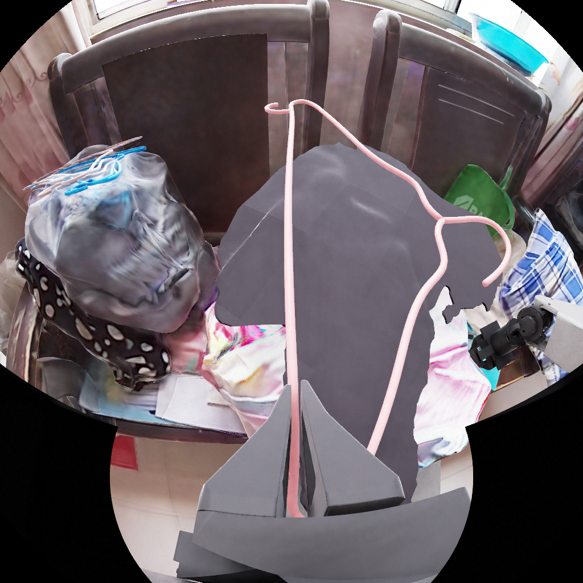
<question>what depth is the plastic clothes hanger near [60, 179] at
Tell me briefly.</question>
<answer>6.3 in, roughly.</answer>
<question>Estimate the distance between the camera and the spot at [399, 551]. Tell me briefly.</question>
<answer>Somewhere near 1.2 in.</answer>
<question>Find out if the pink clothes hanger near [291, 484] is farther than 10 in from the camera</question>
<answer>no</answer>
